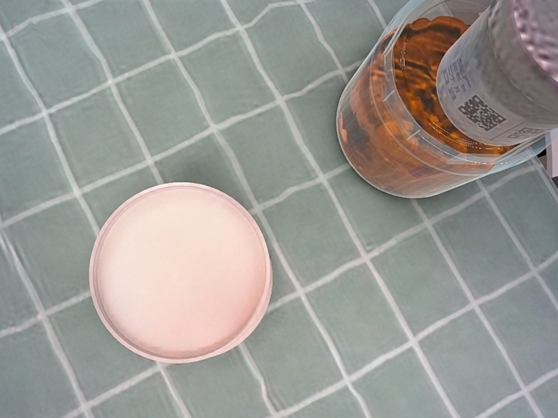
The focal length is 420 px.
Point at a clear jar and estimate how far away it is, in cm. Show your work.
Position in the image: (360, 149)
Opposite edges: (347, 85), (439, 193)
Size in pixels = sqrt((439 - 347)**2 + (193 - 85)**2) = 142 px
Physical size ~ 7.1 cm
Depth = focal length * physical size / size in pixels = 420 * 7.1 / 142 = 21.0 cm
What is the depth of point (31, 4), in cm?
22.8
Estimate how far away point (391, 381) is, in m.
0.209
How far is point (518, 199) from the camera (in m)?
0.232
